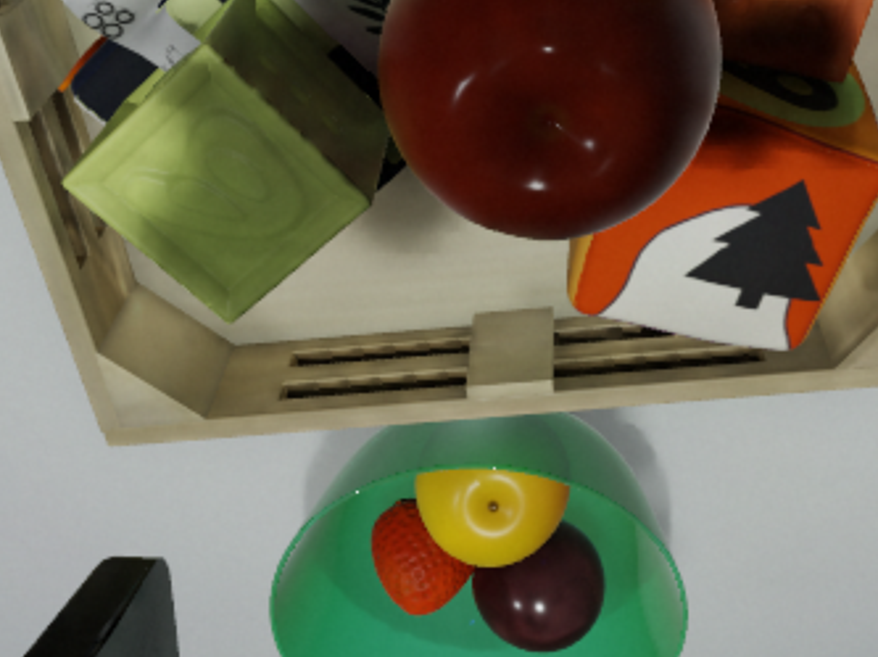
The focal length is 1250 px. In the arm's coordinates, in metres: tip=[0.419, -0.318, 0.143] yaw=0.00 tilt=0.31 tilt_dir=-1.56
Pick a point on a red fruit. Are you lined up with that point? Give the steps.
Red fruit: at (541, 72)
Where the gripper would land: (551, 163)
Offset right in the image ≈ -0.002 m
Offset up in the image ≈ 0.021 m
Image right, in the arm's axes = (cos(yaw), sin(yaw)) = (cos(0.00), sin(0.00)) = (1.000, 0.000)
Image up, in the arm's axes = (-sin(yaw), cos(yaw)) = (0.000, 1.000)
Move = offset right · image right + offset up · image up = -0.002 · (1.000, 0.000) + 0.021 · (0.000, 1.000) = (-0.002, 0.021) m
New position = tip + move = (0.419, -0.318) + (-0.002, 0.021) = (0.417, -0.297) m
Distance to move = √((-0.002)² + 0.021²) = 0.021 m
Lined up (within 0.02 m)? 0.021 ≥ 0.02, so no
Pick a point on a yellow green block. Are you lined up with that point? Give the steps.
Yellow green block: at (230, 191)
Where the gripper would land: (551, 163)
Offset right in the image ≈ -0.078 m
Offset up in the image ≈ -0.026 m
Image right, in the arm's axes = (cos(yaw), sin(yaw)) = (cos(0.00), sin(0.00)) = (1.000, 0.000)
Image up, in the arm's axes = (-sin(yaw), cos(yaw)) = (0.000, 1.000)
Move = offset right · image right + offset up · image up = -0.078 · (1.000, 0.000) + (-0.026) · (0.000, 1.000) = (-0.078, -0.026) m
New position = tip + move = (0.419, -0.318) + (-0.078, -0.026) = (0.341, -0.344) m
Distance to move = √((-0.078)² + (-0.026)²) = 0.082 m
Lined up (within 0.02 m)? 0.082 ≥ 0.02, so no
